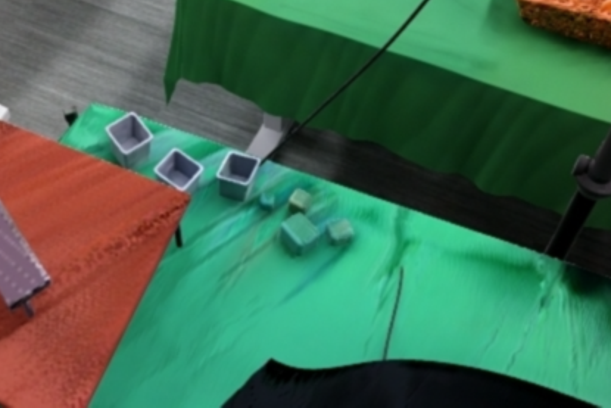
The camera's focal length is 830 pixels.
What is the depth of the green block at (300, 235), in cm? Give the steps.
Real size ≈ 4.9 cm
Opposite edges: (285, 219), (312, 248)
Size in the image = √((312 - 285)² + (248 - 219)²) = 40 px
Distance = focal length · real size / size in the image = 830 · 4.9 / 40 = 101.7 cm
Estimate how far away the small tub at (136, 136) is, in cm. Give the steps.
Real size ≈ 7.0 cm
Opposite edges: (117, 119), (144, 162)
Size in the image = √((144 - 117)² + (162 - 119)²) = 51 px
Distance = focal length · real size / size in the image = 830 · 7.0 / 51 = 113.9 cm
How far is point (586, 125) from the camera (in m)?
1.303
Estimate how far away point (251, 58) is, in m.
1.569
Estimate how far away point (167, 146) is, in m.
1.168
